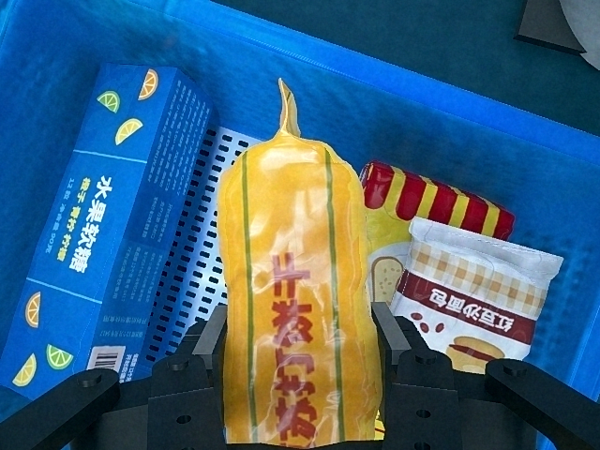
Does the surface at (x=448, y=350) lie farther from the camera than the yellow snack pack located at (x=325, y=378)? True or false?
True

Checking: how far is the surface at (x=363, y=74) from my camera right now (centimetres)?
Roughly 23.5 cm from the viewpoint.

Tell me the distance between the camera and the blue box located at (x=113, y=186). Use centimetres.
27.0 cm, roughly.

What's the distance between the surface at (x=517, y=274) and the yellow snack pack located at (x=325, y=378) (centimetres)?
I'd say 17.3 cm.

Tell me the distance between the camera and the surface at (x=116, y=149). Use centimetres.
About 27.6 cm.

